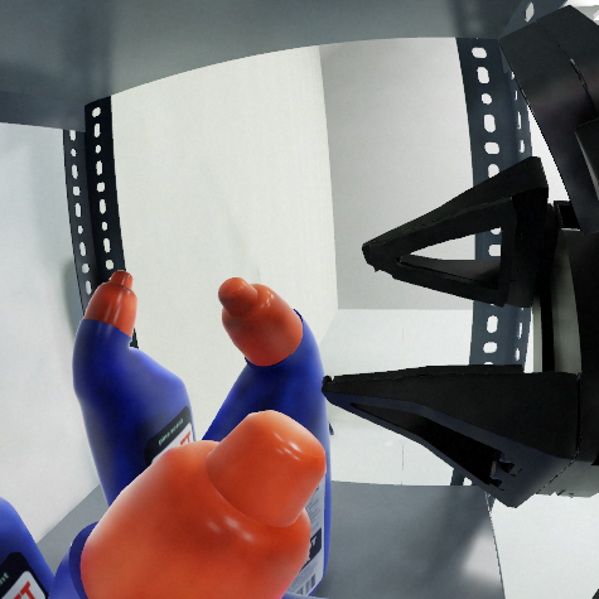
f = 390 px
> Is the surface at x=40, y=579 nearer to the point the photo was taken from than the surface at x=120, y=412?
yes
> Tell me how far into the scene the surface at x=505, y=281 sits, measured from the camera. In centimeters, please.
14.8
> What is the depth value of the surface at x=126, y=463 (centimeters)?
19.9
> From this vantage point, how far off is the surface at x=111, y=339 (centimeters)?
19.5
> In this photo, does the surface at x=172, y=386 lie less than 13cm from the point the shot was taken from?
no
> does the camera sit more than 8cm from the surface at x=100, y=300
yes
> Straight-line distance, the surface at x=100, y=300 to the surface at x=505, y=281 (centimeters)?
20.7
